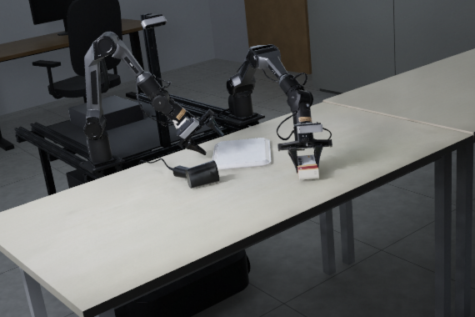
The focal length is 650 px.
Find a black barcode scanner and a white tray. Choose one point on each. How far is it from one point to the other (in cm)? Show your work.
Black barcode scanner: pixel (192, 175), depth: about 195.3 cm
White tray: pixel (242, 154), depth: about 216.0 cm
Gap across the image: about 17.6 cm
Depth gap = 216.0 - 195.3 = 20.7 cm
Distance = sqrt(gap across the image^2 + depth gap^2) = sqrt(17.6^2 + 20.7^2) = 27.2 cm
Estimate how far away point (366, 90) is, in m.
2.73
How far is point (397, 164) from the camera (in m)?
1.96
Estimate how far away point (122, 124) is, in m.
2.71
